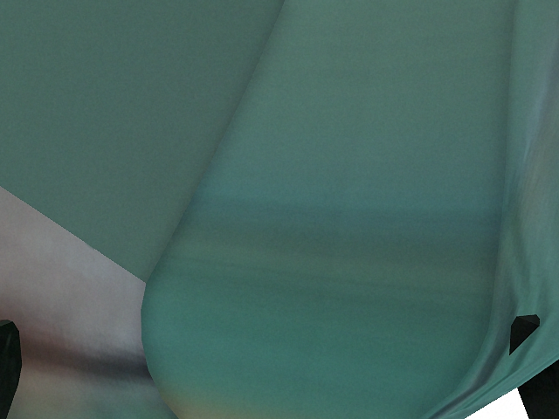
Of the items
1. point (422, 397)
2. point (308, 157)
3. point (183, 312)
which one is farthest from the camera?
point (308, 157)

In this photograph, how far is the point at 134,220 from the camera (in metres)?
0.136

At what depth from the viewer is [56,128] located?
0.103 meters

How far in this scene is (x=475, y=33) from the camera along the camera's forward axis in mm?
168

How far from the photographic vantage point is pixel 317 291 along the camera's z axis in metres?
0.138

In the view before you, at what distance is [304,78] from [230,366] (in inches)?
5.14

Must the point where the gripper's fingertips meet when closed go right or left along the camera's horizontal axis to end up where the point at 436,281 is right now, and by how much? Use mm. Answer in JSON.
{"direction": "right", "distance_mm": 52}

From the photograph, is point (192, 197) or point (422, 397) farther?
point (192, 197)

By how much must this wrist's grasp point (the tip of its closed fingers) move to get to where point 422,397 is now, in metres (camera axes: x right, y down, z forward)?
(0.043, 0.023, 0.044)

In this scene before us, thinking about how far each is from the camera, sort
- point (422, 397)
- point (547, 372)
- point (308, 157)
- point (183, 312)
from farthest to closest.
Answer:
point (308, 157)
point (183, 312)
point (422, 397)
point (547, 372)

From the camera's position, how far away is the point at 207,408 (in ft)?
0.417

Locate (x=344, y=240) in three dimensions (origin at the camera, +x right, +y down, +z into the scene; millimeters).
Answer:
(24, 12, 144)

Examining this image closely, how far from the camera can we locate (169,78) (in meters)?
0.138

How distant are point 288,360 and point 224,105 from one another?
111 mm

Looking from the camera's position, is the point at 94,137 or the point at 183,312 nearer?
the point at 94,137

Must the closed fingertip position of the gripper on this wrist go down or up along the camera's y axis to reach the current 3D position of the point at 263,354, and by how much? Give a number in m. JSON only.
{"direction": "down", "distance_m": 0.018}

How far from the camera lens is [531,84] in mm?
116

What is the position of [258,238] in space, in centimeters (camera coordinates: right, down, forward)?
(-0.8, 1.2, 15.1)

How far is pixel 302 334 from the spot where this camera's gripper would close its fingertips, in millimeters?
64

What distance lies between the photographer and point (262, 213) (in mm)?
156

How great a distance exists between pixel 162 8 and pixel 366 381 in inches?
5.47

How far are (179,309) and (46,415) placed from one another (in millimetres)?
69

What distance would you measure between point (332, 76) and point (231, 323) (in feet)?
0.392

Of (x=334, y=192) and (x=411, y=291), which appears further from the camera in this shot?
(x=334, y=192)

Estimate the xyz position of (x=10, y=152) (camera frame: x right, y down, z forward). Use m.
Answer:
(-0.067, -0.014, 0.093)

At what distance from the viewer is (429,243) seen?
0.436 ft

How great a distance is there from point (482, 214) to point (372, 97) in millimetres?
70
